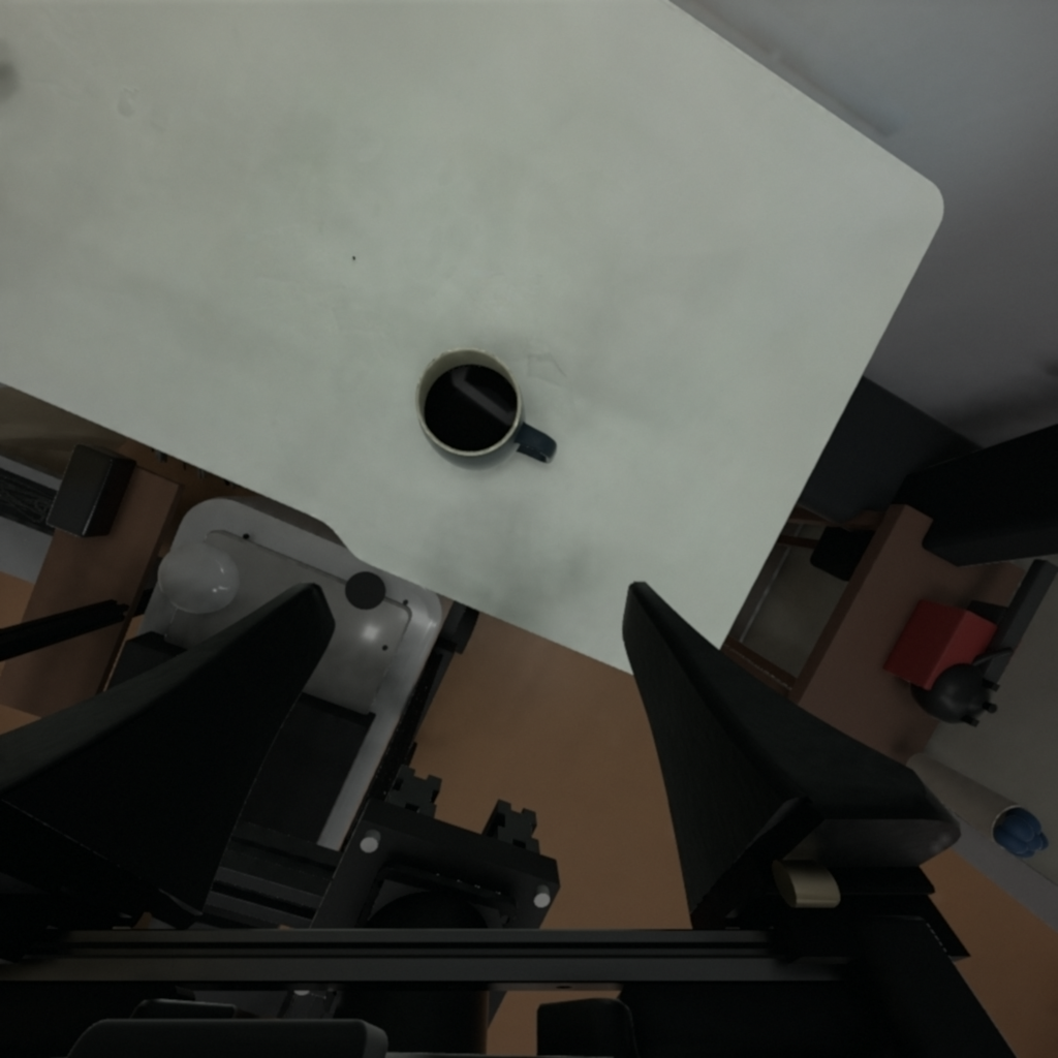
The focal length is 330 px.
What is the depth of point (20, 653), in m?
0.45
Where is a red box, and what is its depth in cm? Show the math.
Pixel: (923, 634)
Opposite edges: (918, 685), (961, 608)
Apparent span = √((961 − 918)² + (685 − 608)²) = 88 px
Real span ≈ 14.0 cm
Distance = focal length × real span ÷ apparent span = 330 × 14.0 ÷ 88 = 52.5 cm
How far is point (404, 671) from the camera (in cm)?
61.3
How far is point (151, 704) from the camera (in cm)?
6.2
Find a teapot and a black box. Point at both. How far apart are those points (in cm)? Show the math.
Teapot: at (955, 694), depth ≈ 51.7 cm
Black box: at (74, 508), depth ≈ 51.0 cm
Difference across the image ≈ 138.1 cm
Depth difference = 51.7 − 51.0 = 0.7 cm
Straight-line distance = √(difference across the image² + depth difference²) = √(138.1² + 0.7²) = 138.1 cm
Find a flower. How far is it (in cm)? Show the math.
Pixel: (1016, 833)
Opposite edges: (1010, 852), (1036, 817)
Apparent span = √((1036 − 1010)² + (852 − 817)²) = 44 px
Real span ≈ 5.9 cm
Distance = focal length × real span ÷ apparent span = 330 × 5.9 ÷ 44 = 44.3 cm
